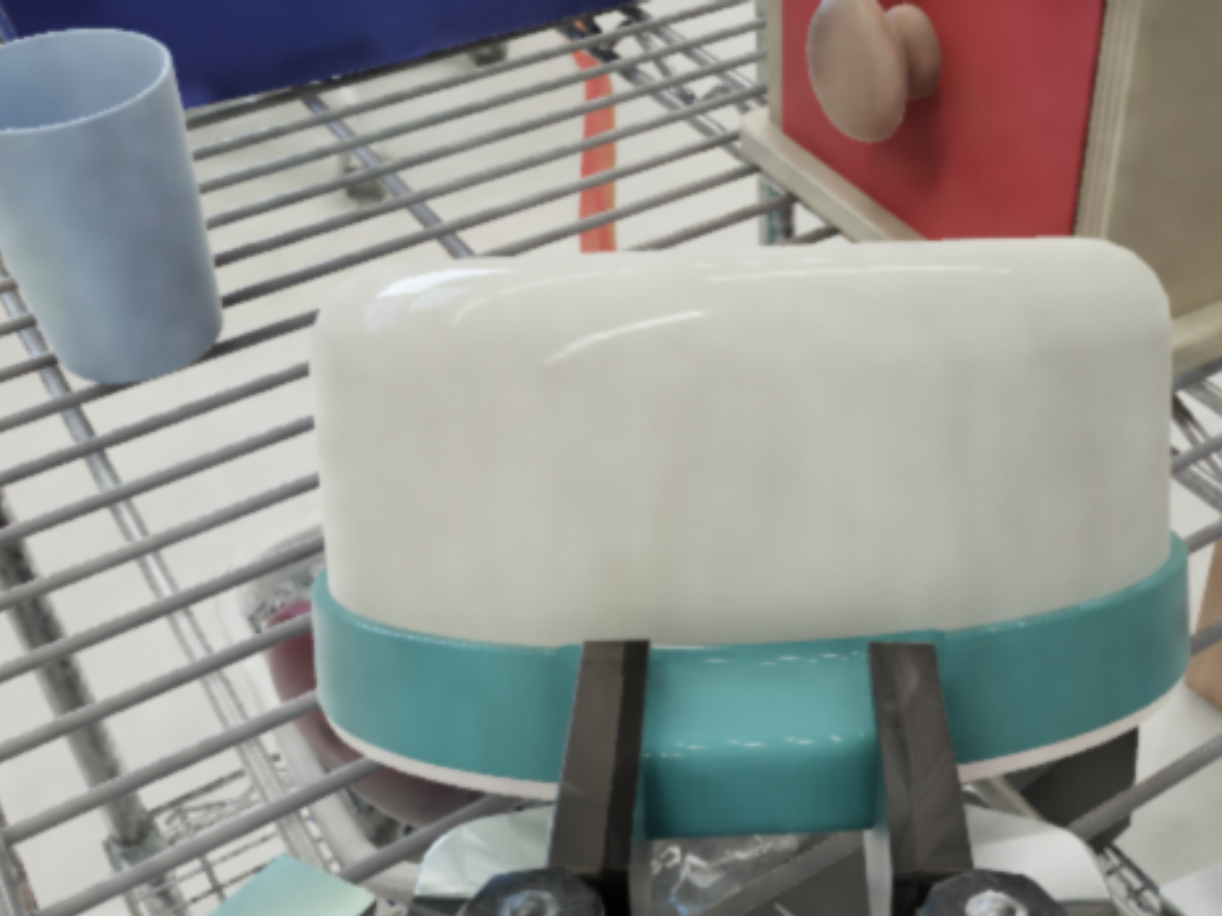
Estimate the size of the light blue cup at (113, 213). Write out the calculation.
Actual size ~ 7.8 cm
Edge pixels: (26, 38), (188, 363)
Apparent size = sqrt((188 - 26)**2 + (363 - 38)**2) = 363 px
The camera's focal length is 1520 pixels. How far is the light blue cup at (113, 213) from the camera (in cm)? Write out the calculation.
Distance = focal length * actual size / apparent size = 1520 * 7.8 / 363 = 32.7 cm
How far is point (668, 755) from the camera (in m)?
0.148
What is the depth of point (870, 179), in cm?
38.3
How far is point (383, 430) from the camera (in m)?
0.180
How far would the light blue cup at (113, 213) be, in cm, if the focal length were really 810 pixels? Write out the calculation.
Distance = focal length * actual size / apparent size = 810 * 7.8 / 363 = 17.4 cm
